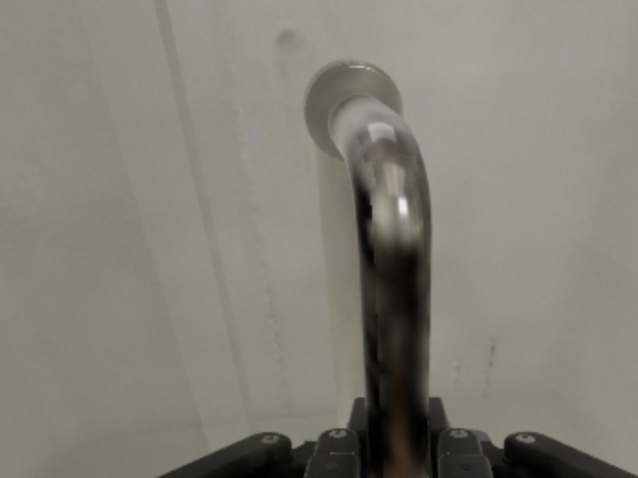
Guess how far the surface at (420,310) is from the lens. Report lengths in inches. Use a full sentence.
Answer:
Looking through the camera, the surface at (420,310) is about 5 inches away.
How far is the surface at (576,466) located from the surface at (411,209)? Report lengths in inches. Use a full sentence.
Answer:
Measured in 3D, the distance from the surface at (576,466) to the surface at (411,209) is 3 inches.
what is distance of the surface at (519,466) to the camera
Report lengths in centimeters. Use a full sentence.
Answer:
The z-distance from the camera to the surface at (519,466) is 11 centimeters.
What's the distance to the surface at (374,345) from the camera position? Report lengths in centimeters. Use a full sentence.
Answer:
The distance from the camera to the surface at (374,345) is 13 centimeters.
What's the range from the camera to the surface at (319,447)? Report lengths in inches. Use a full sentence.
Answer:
Measured from the camera, the surface at (319,447) is 5 inches away.
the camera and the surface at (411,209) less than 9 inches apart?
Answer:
Yes
